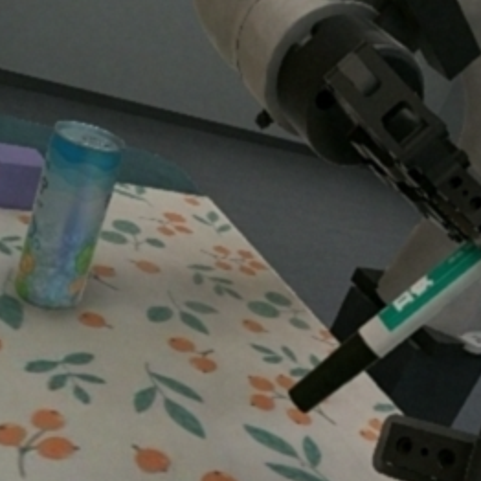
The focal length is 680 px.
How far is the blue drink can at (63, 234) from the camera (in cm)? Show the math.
Physical size ≈ 15.2 cm
Endpoints: (45, 308), (92, 126)
Size in pixels = √((92 - 45)² + (308 - 126)²) = 188 px
Depth = focal length · physical size / size in pixels = 680 · 15.2 / 188 = 55.0 cm
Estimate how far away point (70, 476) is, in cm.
40.9
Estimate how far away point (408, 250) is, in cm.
82.2
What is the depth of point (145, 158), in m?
1.03
